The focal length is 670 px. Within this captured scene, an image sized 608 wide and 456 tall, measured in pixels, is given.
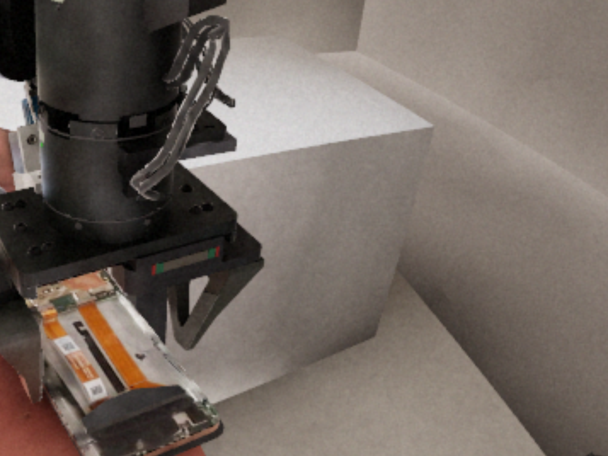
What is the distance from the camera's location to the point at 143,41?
0.226 meters

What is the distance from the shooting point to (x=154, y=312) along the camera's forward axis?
0.792 meters

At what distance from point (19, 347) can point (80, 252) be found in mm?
48

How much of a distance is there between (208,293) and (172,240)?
0.055 m

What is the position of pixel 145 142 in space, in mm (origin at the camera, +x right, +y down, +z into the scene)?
(-60, -33, 249)

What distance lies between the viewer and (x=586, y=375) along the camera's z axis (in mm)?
1779

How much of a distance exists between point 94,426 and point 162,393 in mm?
41

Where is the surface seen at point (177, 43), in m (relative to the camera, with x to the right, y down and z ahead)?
(-0.046, -0.070, 0.244)

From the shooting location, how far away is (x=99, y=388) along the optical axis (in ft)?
1.080

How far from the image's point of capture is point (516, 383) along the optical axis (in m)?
1.703

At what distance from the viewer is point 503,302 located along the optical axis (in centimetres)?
201.0

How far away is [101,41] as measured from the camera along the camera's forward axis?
0.219 metres

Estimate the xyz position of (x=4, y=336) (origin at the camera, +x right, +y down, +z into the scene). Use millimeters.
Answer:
(-118, 42, 245)

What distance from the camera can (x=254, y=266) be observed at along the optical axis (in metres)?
0.316

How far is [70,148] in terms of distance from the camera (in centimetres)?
24.2
